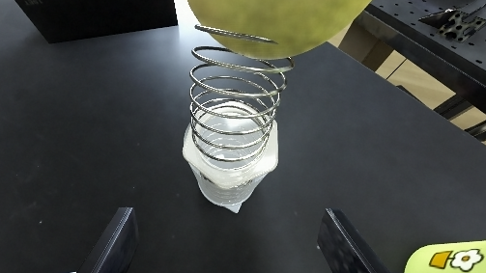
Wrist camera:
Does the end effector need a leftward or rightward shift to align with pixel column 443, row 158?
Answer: Right.
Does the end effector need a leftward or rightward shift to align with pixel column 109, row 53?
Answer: Left.
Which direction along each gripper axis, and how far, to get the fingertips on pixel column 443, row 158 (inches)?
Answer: Right: 8.1 inches, then down: 0.8 inches, then forward: 2.9 inches.
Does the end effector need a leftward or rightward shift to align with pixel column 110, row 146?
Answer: Left.
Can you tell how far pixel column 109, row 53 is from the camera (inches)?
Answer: Roughly 10.8 inches.
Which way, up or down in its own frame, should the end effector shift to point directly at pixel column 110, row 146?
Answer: Down.
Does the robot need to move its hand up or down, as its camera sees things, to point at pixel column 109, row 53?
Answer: Up.
